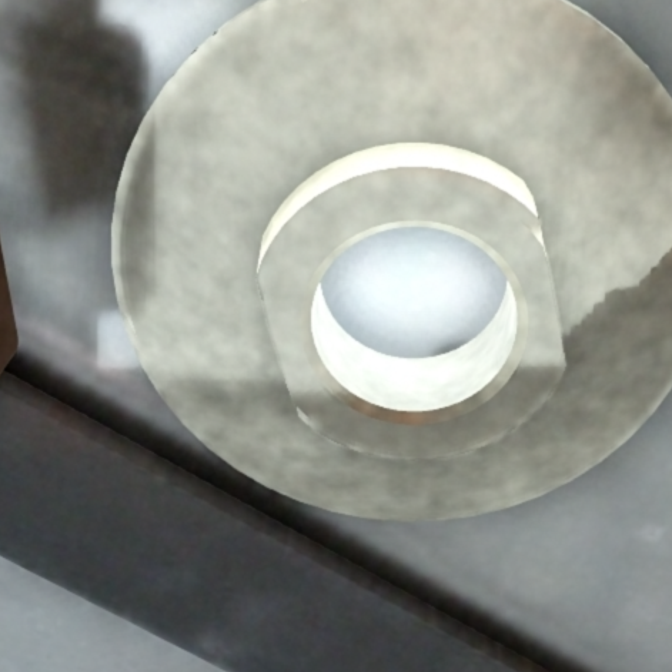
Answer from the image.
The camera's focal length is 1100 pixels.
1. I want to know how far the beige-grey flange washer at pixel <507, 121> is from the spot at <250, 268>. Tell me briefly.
24 millimeters
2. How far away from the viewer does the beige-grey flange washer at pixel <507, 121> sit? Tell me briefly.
Roughly 84 millimeters from the viewpoint.
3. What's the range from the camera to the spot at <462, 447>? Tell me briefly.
Estimated at 91 millimeters.
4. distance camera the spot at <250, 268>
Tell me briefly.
Approximately 91 millimeters.
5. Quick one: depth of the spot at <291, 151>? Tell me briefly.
Roughly 86 millimeters from the viewpoint.
